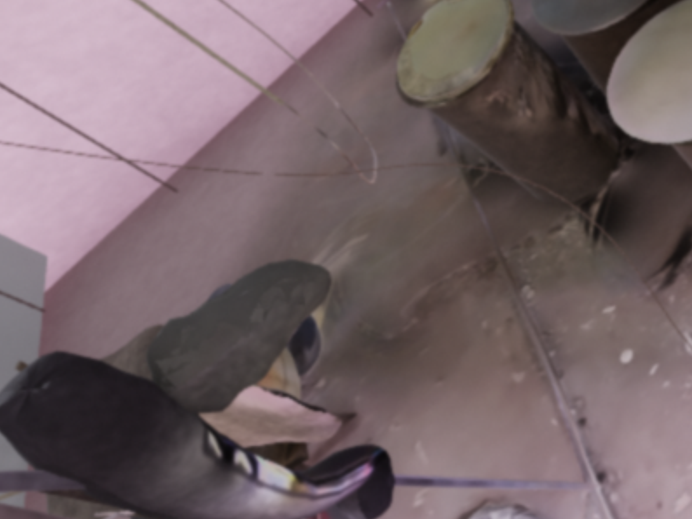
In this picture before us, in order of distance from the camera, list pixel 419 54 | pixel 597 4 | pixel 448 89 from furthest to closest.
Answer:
pixel 419 54
pixel 448 89
pixel 597 4

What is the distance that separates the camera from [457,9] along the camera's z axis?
241.0cm

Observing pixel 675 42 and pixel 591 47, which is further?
pixel 591 47

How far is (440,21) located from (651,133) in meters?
0.91

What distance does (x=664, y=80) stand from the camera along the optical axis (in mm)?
1784

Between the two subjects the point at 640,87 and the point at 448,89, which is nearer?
the point at 640,87

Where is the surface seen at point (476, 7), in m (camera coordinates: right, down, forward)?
(0.400, -0.769, 2.351)

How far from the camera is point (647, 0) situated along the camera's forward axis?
1960 millimetres

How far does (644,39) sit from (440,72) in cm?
63.2

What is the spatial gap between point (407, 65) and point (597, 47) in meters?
0.60

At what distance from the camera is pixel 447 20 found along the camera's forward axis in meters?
2.42

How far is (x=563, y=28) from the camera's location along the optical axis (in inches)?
81.73

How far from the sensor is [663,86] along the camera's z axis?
1782 mm

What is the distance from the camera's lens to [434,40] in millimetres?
2419

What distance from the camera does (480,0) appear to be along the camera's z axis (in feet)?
7.73

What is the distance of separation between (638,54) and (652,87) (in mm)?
120

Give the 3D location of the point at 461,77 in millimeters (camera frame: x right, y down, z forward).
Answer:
(339, -535, 2264)
